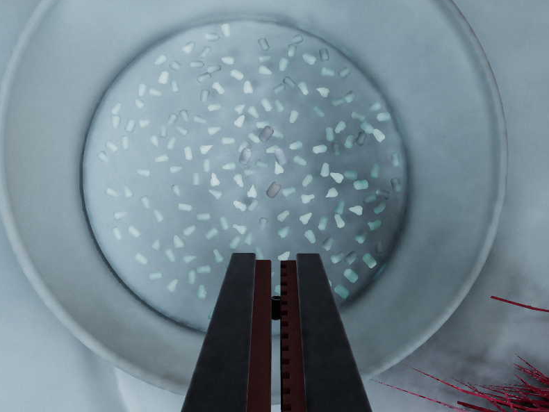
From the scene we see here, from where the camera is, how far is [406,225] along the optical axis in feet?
0.760

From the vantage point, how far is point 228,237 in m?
0.225

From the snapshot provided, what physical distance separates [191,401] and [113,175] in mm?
130

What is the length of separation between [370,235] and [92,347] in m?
0.086

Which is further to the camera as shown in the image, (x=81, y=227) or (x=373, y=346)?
(x=81, y=227)

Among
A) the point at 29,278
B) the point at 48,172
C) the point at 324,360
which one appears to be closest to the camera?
the point at 324,360

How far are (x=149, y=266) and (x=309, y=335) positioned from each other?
0.107 m

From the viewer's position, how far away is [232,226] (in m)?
0.225

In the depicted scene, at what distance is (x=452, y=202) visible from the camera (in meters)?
0.215

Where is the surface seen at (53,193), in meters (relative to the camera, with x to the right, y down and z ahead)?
(-0.057, -0.003, 0.211)

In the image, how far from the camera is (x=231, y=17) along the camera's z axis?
24.0 centimetres

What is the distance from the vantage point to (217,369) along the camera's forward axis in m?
0.114

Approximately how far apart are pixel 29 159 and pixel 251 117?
0.206 feet

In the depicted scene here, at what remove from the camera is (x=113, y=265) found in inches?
8.76

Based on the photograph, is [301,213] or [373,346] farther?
[301,213]

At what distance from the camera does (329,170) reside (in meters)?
0.231

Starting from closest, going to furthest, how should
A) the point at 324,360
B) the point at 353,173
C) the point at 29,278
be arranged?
the point at 324,360 → the point at 29,278 → the point at 353,173

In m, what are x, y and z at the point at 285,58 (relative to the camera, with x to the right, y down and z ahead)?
(0.003, -0.043, 0.236)

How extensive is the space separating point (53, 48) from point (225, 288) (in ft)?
0.315

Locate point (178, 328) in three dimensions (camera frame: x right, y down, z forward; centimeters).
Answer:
(-2.6, 3.3, 22.1)

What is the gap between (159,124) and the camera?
0.750 feet

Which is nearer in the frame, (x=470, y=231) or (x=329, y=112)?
(x=470, y=231)

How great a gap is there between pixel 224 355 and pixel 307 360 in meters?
0.012
